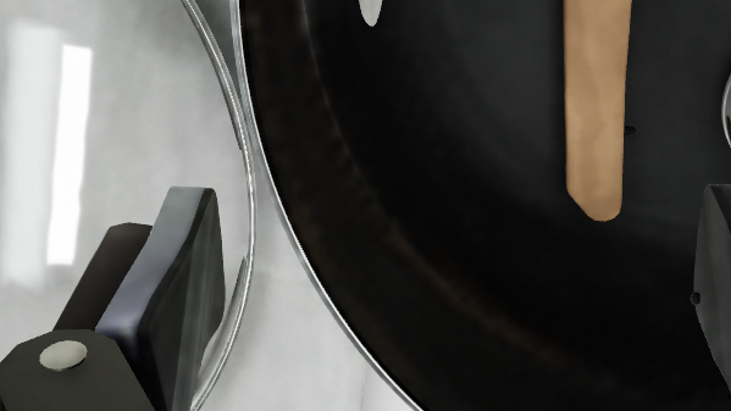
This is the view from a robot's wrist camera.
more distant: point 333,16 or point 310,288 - point 310,288
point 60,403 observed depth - 11.0 cm
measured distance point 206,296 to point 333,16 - 14.2 cm
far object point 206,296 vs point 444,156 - point 444,156
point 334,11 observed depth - 28.3 cm
